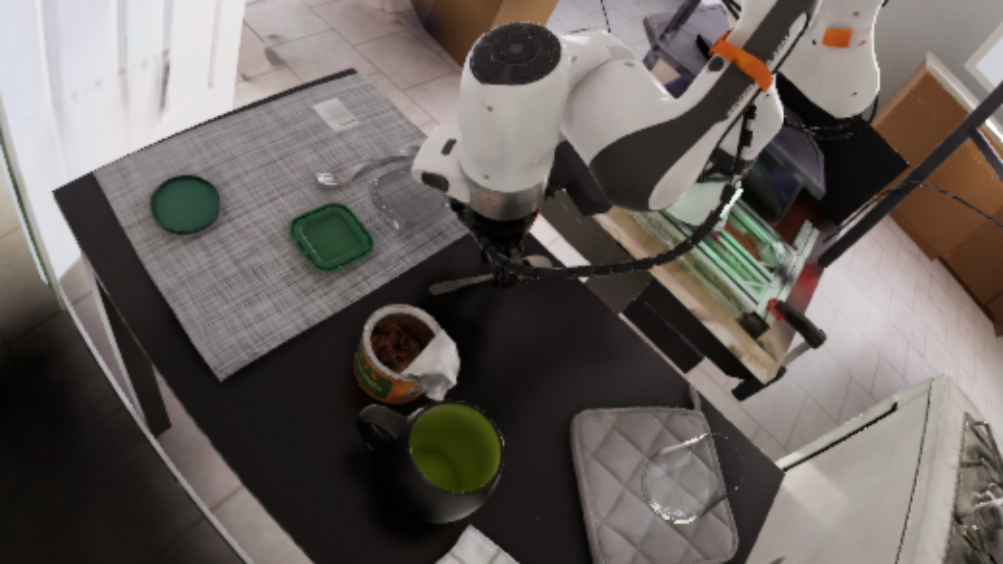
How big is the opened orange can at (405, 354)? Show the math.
Physical size ≈ 10.5 cm
Opposite edges: (354, 354), (458, 354)
Size in the image = 458 - 354 = 104 px
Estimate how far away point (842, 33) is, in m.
0.643
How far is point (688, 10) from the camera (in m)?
1.032
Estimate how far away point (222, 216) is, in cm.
62.7
